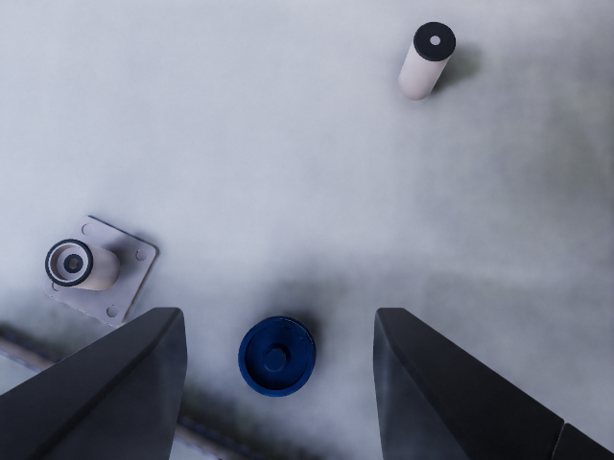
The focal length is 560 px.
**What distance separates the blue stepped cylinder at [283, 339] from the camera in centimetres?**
Around 9.9 cm.

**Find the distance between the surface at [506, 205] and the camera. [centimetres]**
Around 11.6 cm.

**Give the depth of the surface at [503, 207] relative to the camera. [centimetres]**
Around 11.6 cm.

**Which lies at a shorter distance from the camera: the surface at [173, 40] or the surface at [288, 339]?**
The surface at [288, 339].

